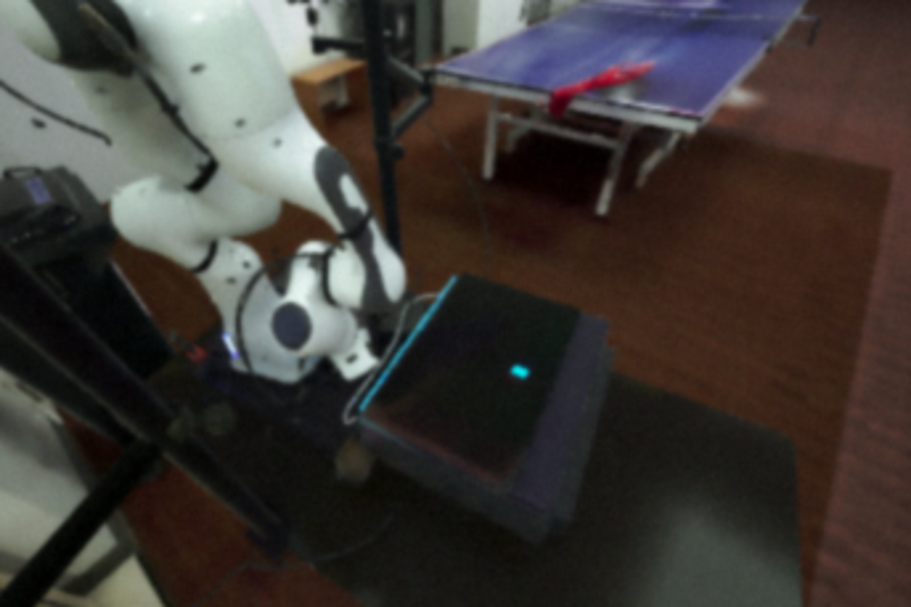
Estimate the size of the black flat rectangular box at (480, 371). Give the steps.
True size ≈ 30.3 cm
Edge pixels: (410, 336), (579, 421)
Size in the image = √((579 − 410)² + (421 − 336)²) = 189 px
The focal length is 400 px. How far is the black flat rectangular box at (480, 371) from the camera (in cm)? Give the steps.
Depth = focal length × true size ÷ size in the image = 400 × 30.3 ÷ 189 = 64.1 cm
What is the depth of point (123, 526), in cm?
146.7
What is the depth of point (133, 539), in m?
1.43
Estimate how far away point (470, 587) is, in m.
0.60
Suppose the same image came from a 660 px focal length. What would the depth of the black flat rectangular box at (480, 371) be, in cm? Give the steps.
Depth = focal length × true size ÷ size in the image = 660 × 30.3 ÷ 189 = 105.8 cm
